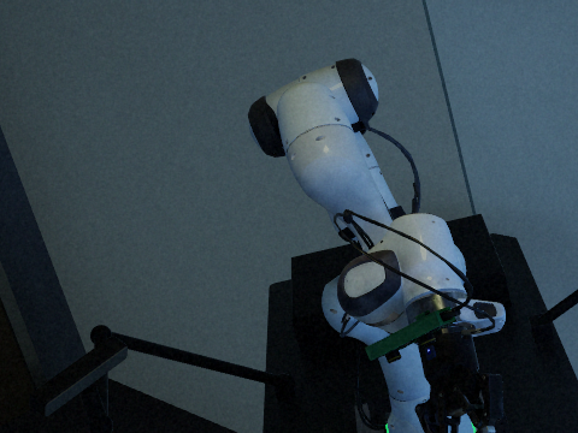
What's the range from the camera to the spot at (163, 350)?
2.33 metres

I want to know how far the spot at (407, 357) is from the camera.
2.10 metres

distance from the spot at (163, 350) to the spot at (337, 153)?
0.65 metres

How much distance separates the camera from the spot at (394, 324)?
1.80 metres

Please compute the straight-line distance between the spot at (287, 348) and the spot at (407, 357).
0.80 metres

Estimate the camera's range to the spot at (287, 348).
2.87 metres

i need the depth for the spot at (337, 153)
1.87 metres

